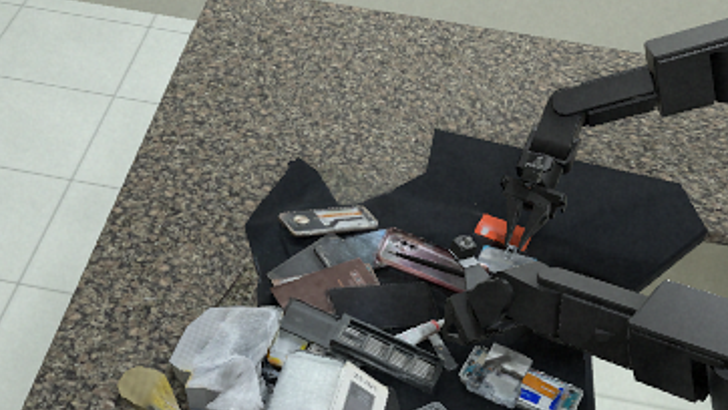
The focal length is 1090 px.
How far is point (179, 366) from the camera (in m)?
1.479
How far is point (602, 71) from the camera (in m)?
2.206
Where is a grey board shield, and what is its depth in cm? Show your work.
Pixel: (513, 368)
Endpoints: (476, 364), (520, 384)
Apparent span = √((520 − 476)² + (384 − 364)²) = 48 px
True span ≈ 6.6 cm
Depth = focal length × true span ÷ apparent span = 1090 × 6.6 ÷ 48 = 149.9 cm
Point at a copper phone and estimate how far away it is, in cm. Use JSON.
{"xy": [308, 290], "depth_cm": 161.5}
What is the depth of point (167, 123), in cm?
195.6
